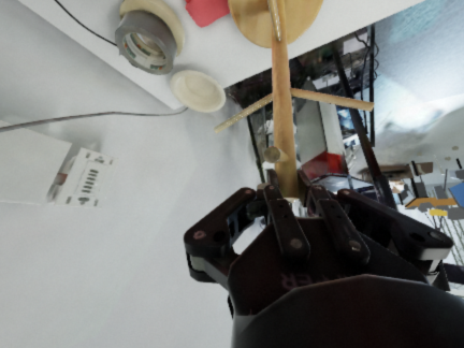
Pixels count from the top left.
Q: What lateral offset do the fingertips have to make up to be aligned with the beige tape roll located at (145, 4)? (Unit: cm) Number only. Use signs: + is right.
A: -23.7
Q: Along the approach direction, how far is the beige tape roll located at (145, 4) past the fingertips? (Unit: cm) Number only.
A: 22.8
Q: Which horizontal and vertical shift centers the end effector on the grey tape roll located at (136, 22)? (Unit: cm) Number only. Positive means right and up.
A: (-24.9, 21.5)
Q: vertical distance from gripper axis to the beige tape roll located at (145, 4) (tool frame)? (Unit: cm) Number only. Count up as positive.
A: 24.8
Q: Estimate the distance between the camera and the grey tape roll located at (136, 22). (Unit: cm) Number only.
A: 29.3
